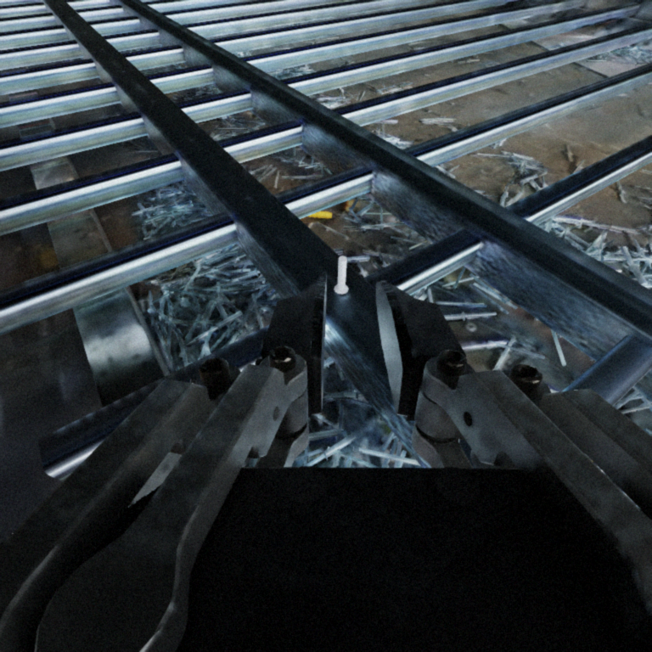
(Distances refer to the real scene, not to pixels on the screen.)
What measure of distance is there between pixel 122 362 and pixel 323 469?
229mm

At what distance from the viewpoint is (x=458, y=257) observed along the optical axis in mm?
255

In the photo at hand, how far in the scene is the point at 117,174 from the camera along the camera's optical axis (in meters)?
0.32

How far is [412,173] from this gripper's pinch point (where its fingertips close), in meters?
0.22

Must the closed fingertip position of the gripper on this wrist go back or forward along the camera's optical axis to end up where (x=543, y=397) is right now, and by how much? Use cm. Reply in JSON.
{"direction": "back", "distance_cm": 7.7}

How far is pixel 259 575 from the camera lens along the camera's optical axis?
0.04 m

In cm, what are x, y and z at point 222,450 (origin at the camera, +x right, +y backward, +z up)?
(-1.3, -4.4, -1.6)

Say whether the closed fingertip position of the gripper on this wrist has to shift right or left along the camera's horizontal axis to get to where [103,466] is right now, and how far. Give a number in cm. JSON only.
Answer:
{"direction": "left", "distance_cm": 3.6}

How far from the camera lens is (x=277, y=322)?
0.09m

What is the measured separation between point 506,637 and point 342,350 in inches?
6.80

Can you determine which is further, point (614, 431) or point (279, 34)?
point (279, 34)

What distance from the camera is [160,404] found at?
2.02 inches

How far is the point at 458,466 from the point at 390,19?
3.231 feet

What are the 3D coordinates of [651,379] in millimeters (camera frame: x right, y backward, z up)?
(191, -204, -32)

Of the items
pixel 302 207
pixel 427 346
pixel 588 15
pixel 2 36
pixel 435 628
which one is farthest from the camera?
pixel 588 15

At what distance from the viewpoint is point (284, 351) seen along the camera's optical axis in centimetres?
7.2

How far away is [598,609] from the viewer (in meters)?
0.04

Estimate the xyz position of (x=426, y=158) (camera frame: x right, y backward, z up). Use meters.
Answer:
(0.103, -0.357, 0.172)

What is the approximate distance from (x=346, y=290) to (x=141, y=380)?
0.14 metres

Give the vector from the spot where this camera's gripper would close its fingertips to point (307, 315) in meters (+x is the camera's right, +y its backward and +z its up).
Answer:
(-0.014, 0.042, -0.012)

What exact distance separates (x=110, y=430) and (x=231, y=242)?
0.561ft

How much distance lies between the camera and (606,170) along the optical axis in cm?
32.5

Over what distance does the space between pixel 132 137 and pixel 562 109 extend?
53.4 centimetres

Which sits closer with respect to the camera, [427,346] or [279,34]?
[427,346]

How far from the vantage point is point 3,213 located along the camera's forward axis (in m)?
0.29

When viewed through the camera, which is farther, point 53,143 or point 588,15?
point 588,15

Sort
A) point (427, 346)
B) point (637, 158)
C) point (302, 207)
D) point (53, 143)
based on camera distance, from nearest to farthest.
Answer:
point (427, 346) < point (302, 207) < point (637, 158) < point (53, 143)
